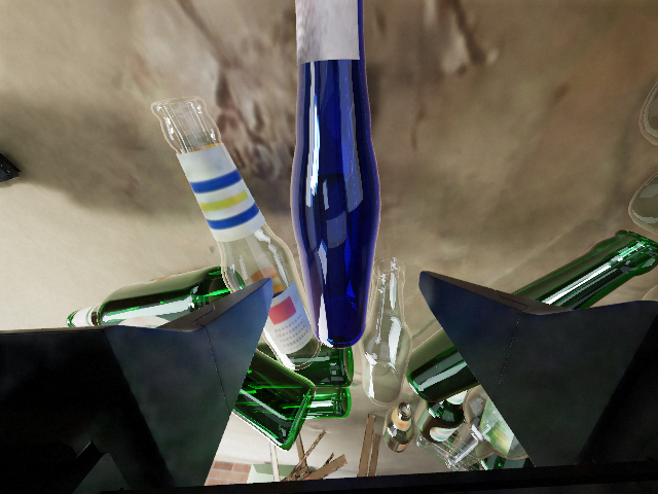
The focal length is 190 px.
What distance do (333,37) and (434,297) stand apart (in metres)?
0.12

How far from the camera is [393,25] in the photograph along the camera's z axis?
0.340 ft

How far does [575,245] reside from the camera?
0.17 metres

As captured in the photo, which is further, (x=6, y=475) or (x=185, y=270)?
(x=185, y=270)

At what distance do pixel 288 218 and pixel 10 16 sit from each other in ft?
0.65

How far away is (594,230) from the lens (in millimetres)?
163

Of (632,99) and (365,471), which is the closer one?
(632,99)

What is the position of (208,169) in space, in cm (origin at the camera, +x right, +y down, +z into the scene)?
(-7.2, -4.6, 11.5)

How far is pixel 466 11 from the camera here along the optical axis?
9.9 cm

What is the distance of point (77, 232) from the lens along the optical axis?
21.7 cm

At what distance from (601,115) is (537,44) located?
64 mm

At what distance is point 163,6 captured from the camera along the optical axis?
107 mm

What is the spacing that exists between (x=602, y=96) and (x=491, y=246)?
0.11 meters

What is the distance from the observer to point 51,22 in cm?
11.5

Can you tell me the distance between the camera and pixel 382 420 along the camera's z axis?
57.9 centimetres

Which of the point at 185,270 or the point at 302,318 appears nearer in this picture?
the point at 302,318

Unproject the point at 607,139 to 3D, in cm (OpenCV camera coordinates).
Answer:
(18.0, -6.9, 12.5)
